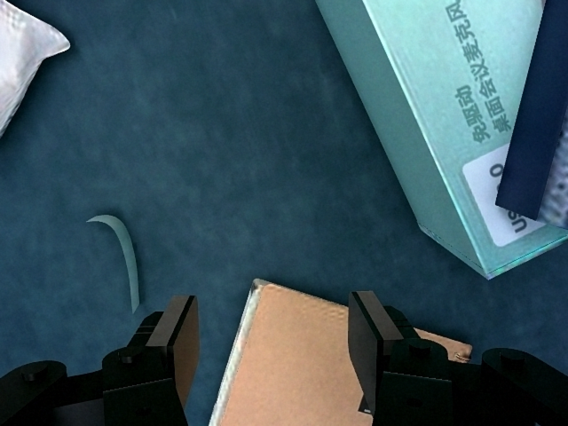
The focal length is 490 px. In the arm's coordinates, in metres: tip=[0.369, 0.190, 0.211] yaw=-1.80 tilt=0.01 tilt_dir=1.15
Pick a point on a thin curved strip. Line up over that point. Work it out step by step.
Thin curved strip: pixel (119, 224)
Spot straight below the gripper: (272, 216)
Error right in the picture ≈ -0.098 m
Error up in the picture ≈ -0.003 m
Picture right, in the arm's axes = (cos(yaw), sin(yaw)) = (cos(-1.80), sin(-1.80)) = (-0.227, -0.974)
Picture up, in the arm's axes = (-sin(yaw), cos(yaw)) = (0.974, -0.227)
Move = error right · picture right + error up · picture up = -0.098 · (-0.227, -0.974) + (-0.003) · (0.974, -0.227) = (0.019, 0.096) m
New position = tip + move = (0.369, 0.190) + (0.019, 0.096) = (0.388, 0.286) m
Length of the move = √(0.019² + 0.096²) = 0.098 m
Already lined up (within 0.02 m)? 0.098 ≥ 0.02, so no
